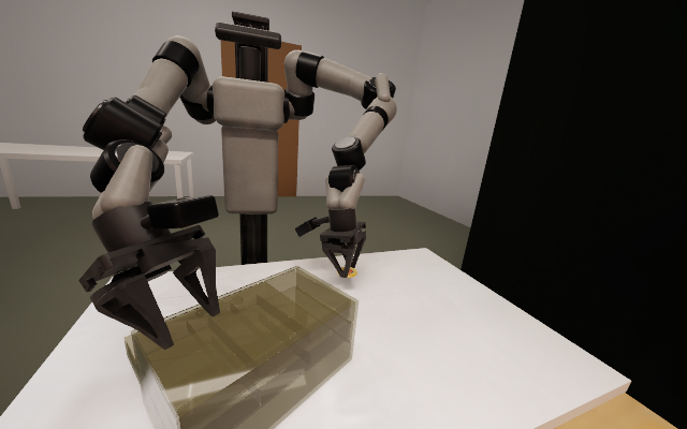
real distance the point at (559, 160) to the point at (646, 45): 42.9 cm.
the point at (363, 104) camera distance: 75.7 cm.
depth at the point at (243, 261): 105.8 cm.
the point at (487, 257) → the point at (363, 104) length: 111.0 cm.
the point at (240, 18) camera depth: 81.6 cm.
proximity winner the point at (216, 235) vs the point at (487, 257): The point at (487, 257).
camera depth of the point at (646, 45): 91.4 cm.
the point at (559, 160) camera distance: 113.3 cm.
